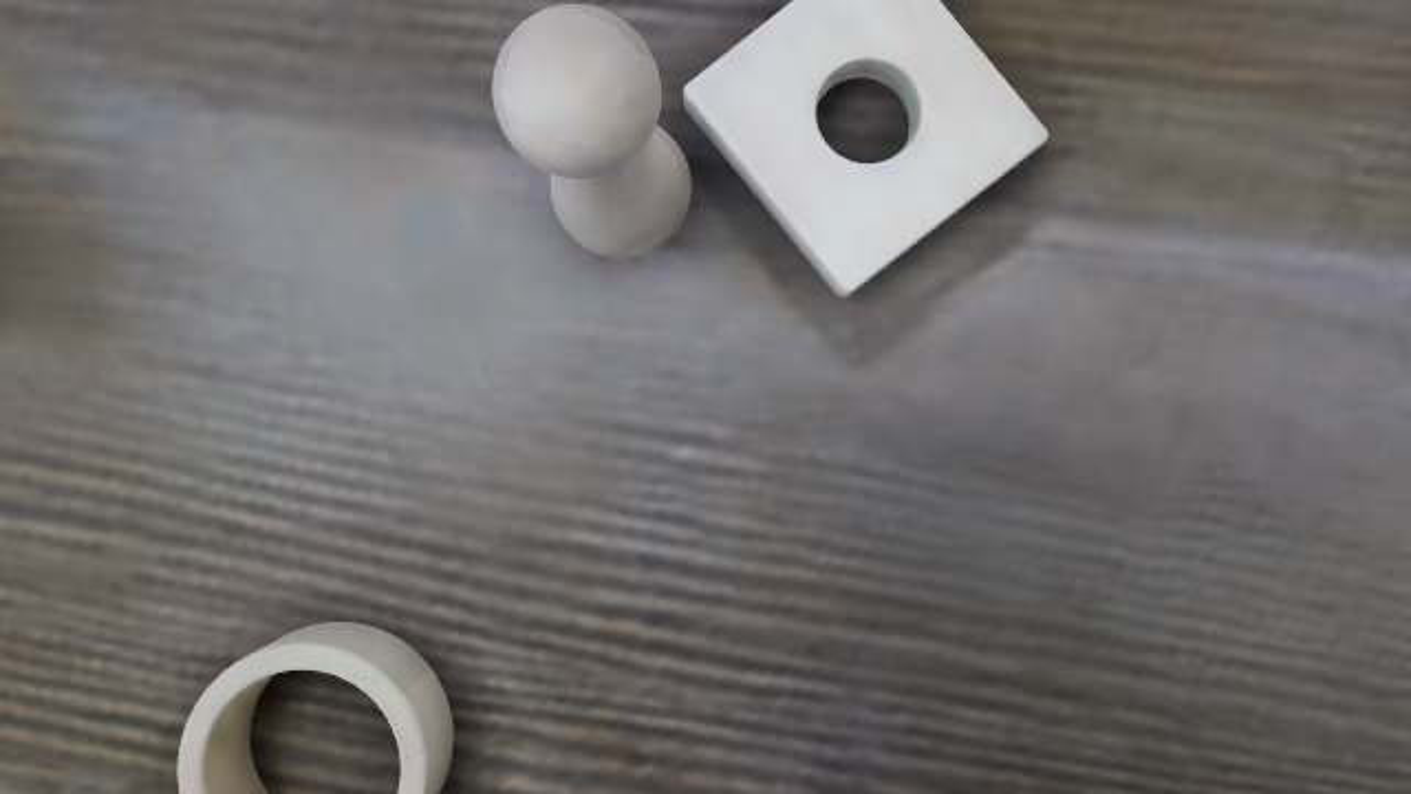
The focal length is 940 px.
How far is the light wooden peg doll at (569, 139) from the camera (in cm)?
11.5
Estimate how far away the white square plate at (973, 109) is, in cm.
15.5
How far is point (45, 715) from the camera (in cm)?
16.7
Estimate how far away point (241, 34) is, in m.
0.168
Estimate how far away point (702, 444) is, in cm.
16.6
